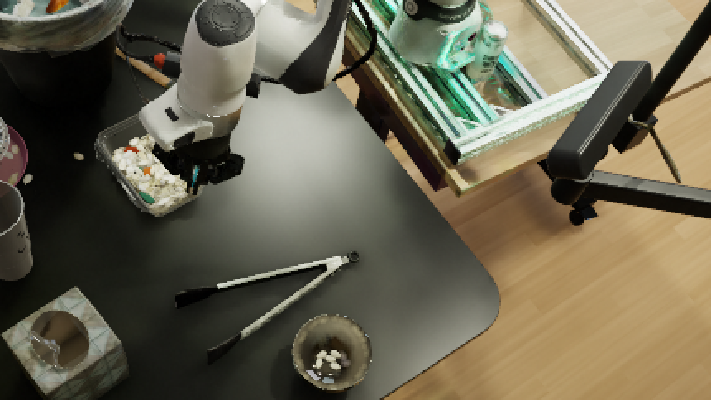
Input: What depth does the camera see the tall plastic cup seen at 7,248 at?
A: 196 cm
B: 113 cm
Output: B
Input: What's the depth to the shiny round bowl seen at 334,334?
A: 30 cm
B: 61 cm
C: 15 cm
D: 125 cm
Output: D
Input: Guess how far the patterned tissue box seen at 57,347 is from the lens.
A: 37 cm
B: 107 cm
C: 63 cm
D: 22 cm
Output: B
Input: What's the depth to the clear plastic box seen at 133,126?
A: 81 cm
B: 136 cm
Output: B
Input: What's the depth to the spot at 447,33?
A: 254 cm
B: 78 cm
C: 43 cm
D: 141 cm
Output: D
